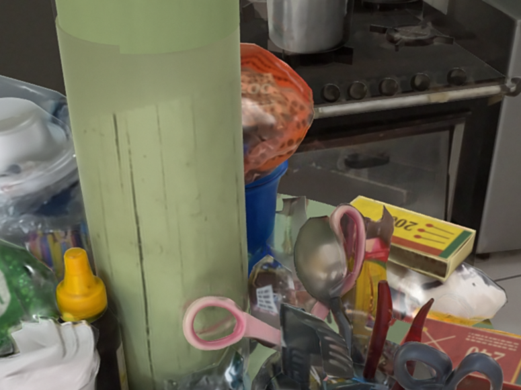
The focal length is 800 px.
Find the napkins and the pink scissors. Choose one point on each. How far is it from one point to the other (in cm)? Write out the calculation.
Napkins: pixel (21, 380), depth ≈ 51.5 cm
Pink scissors: pixel (251, 326), depth ≈ 56.2 cm
Gap across the image ≈ 14.9 cm
Depth gap = 56.2 - 51.5 = 4.7 cm
Straight-line distance = √(gap across the image² + depth gap²) = √(14.9² + 4.7²) = 15.6 cm
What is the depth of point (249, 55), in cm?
67.6
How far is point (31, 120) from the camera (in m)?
0.656
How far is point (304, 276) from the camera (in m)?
0.582
